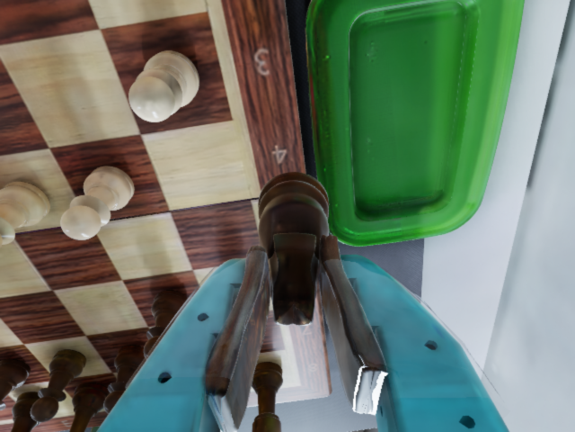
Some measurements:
Camera distance of pixel (153, 106) (cm)?
8.0

Depth-wise, how much farther is pixel (105, 334) than pixel (145, 203) (cm)?
3.8

Need to know if the white pawn at pixel (83, 223) is further from the camera than pixel (169, 307).
no

Report the point-to-point distance between pixel (169, 307) and the white pawn at pixel (83, 223). In cm, please.
6.0

I wonder if pixel (311, 141) is further away from the camera than pixel (51, 186).
yes

What's the distance to pixel (75, 62) from the camera position (cm)?
10.1

